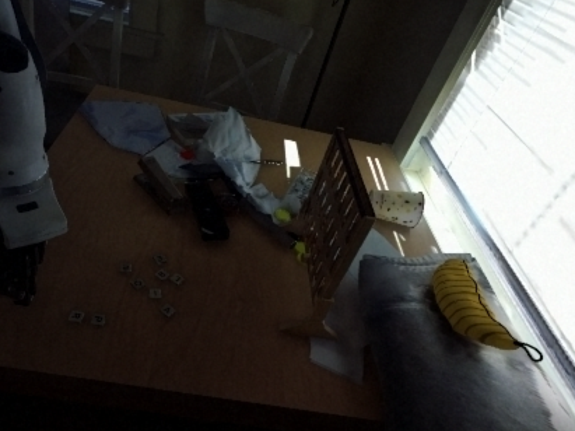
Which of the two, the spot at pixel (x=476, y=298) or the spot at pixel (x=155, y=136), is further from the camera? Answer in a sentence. It's the spot at pixel (x=155, y=136).
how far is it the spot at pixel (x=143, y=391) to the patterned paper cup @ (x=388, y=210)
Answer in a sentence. The distance is about 66.3 cm.
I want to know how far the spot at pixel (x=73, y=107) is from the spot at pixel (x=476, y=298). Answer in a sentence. It comes to 148.1 cm.
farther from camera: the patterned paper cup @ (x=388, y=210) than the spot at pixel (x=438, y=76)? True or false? false
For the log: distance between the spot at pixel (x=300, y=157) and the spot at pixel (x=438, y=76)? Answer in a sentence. It comes to 45.0 cm.
